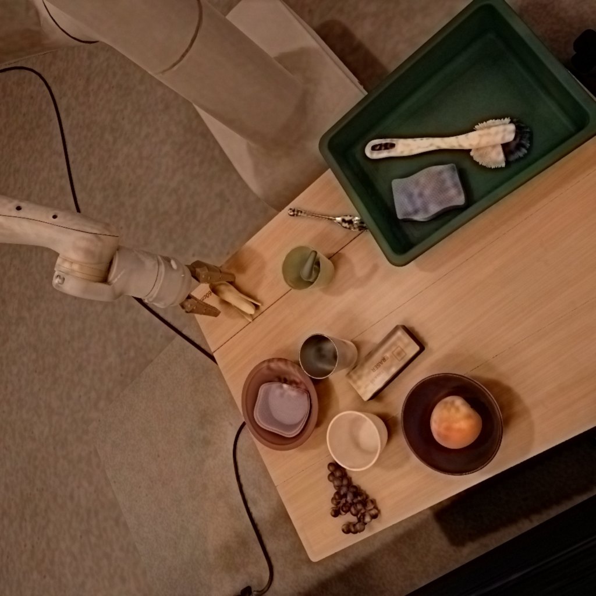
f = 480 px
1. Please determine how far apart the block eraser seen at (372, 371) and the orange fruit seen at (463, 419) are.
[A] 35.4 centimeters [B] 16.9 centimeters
[B] 16.9 centimeters
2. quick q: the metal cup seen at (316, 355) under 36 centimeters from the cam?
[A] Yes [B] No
[B] No
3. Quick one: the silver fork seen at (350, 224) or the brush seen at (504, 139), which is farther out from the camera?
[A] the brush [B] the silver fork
[B] the silver fork
